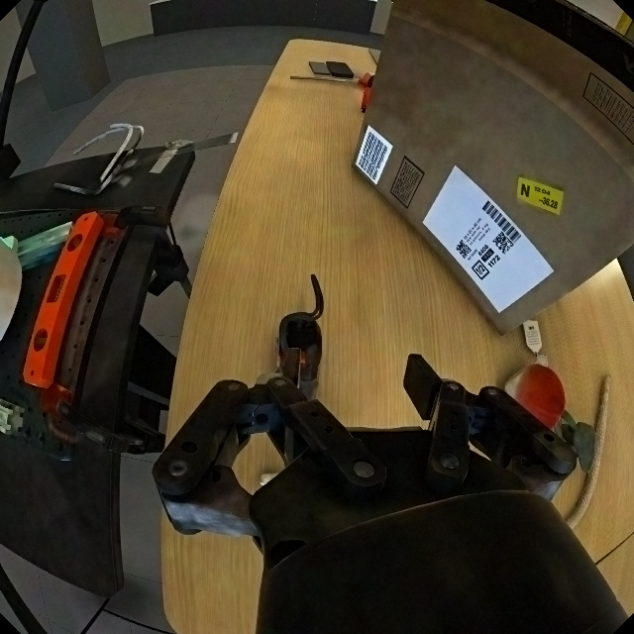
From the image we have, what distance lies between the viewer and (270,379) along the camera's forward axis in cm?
12.1

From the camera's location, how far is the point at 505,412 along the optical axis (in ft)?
0.33

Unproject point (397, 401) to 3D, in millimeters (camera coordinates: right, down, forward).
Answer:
(82, 86, 289)

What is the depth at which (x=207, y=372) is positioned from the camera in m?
0.28

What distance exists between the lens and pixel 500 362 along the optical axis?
321 mm

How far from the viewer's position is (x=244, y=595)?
0.19m

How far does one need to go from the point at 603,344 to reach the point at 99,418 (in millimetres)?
736

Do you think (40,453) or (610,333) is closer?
(40,453)

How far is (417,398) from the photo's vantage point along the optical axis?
146 mm

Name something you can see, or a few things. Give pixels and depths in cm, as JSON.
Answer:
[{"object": "spirit level", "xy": [78, 242], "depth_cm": 25.4}, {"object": "white rope", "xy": [591, 483], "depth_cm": 24.5}]

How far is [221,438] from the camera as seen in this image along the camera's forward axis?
9.0 cm

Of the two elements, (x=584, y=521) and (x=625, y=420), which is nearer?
(x=584, y=521)

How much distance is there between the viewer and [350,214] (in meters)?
0.38

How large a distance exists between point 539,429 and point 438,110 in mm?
307

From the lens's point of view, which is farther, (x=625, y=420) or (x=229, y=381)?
(x=625, y=420)

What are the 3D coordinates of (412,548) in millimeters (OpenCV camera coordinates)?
(13, 33, 32)

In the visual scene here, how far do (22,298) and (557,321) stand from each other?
74.6 centimetres

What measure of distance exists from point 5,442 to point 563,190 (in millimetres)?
617
